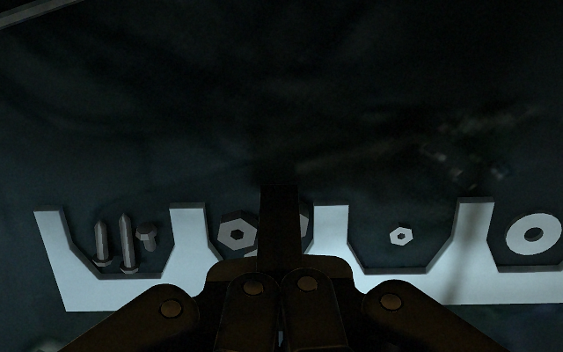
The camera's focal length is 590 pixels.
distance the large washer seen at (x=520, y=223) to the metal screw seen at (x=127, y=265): 14.2 centimeters.
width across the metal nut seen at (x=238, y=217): 1.3 centimeters.
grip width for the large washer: 1.9 centimeters.
